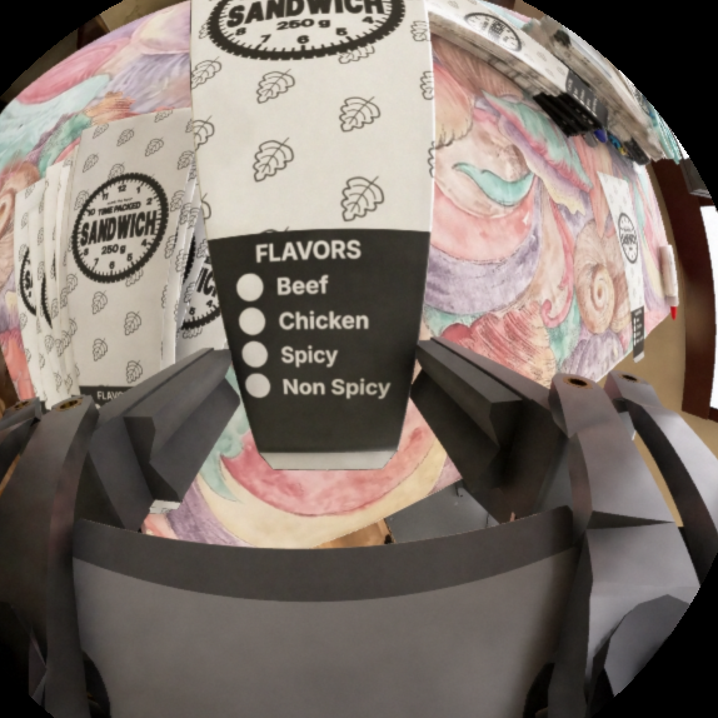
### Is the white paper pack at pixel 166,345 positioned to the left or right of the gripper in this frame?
left

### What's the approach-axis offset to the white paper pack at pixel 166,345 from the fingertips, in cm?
6.4 cm

